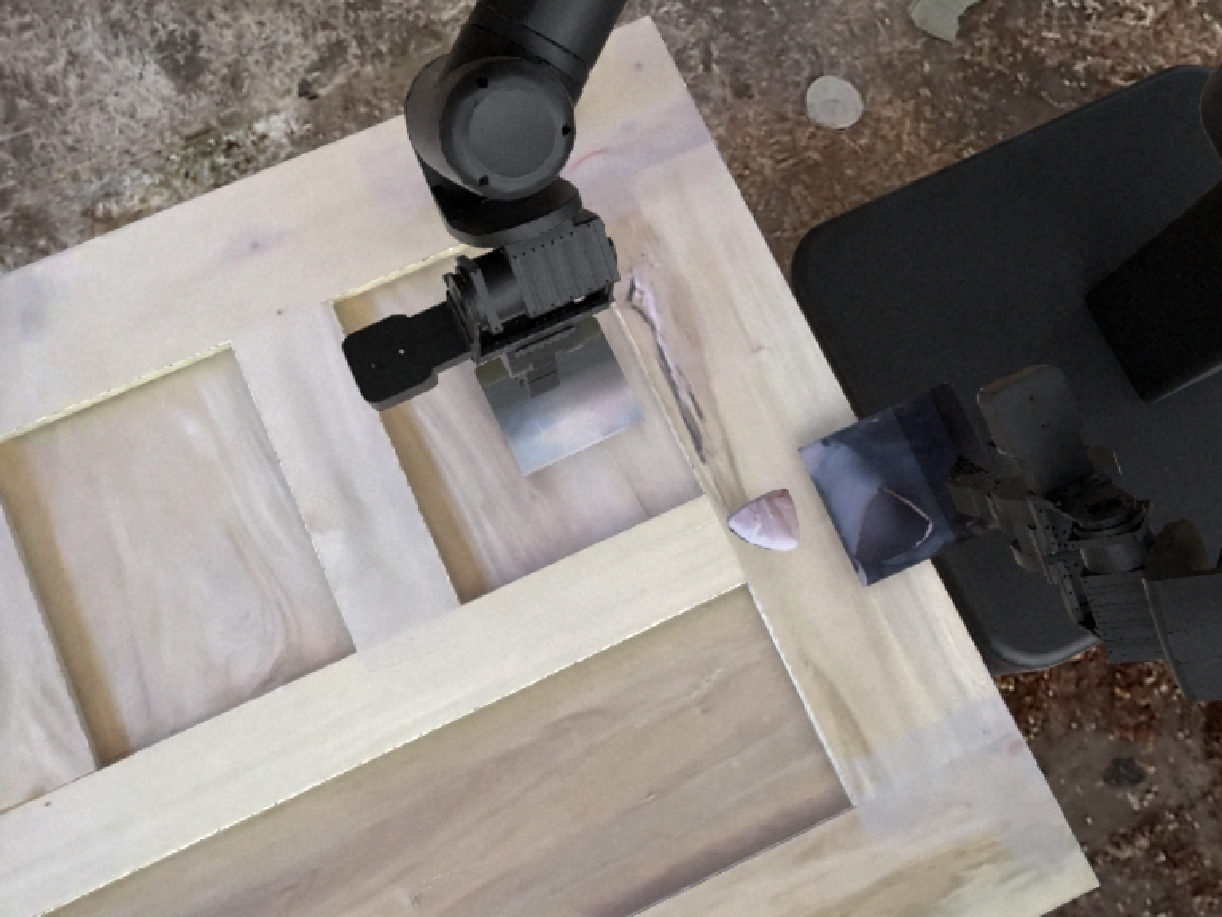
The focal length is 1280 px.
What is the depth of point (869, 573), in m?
1.01
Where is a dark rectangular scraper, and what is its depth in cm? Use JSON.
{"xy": [910, 526], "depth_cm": 101.0}
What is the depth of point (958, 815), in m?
0.98
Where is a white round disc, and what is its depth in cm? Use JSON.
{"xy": [823, 96], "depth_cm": 189.1}
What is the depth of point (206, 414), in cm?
103.8
